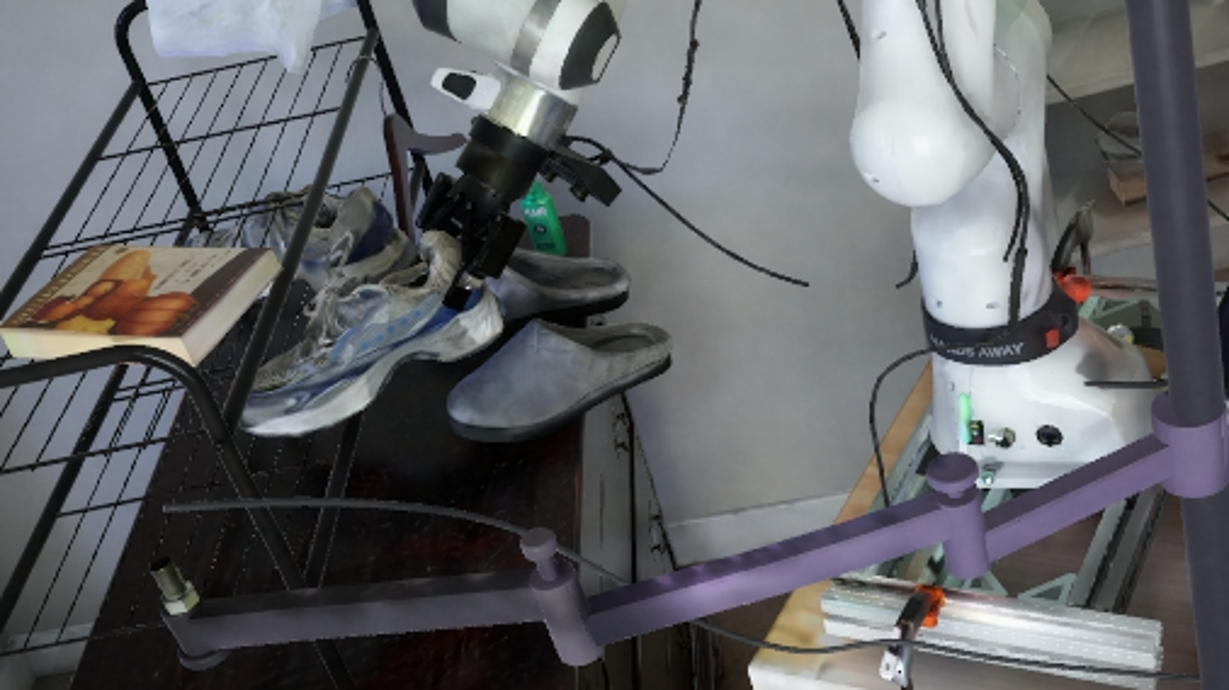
Can you estimate how wide the grey slipper at x=496, y=402 actually is?
=> 0.4 feet.
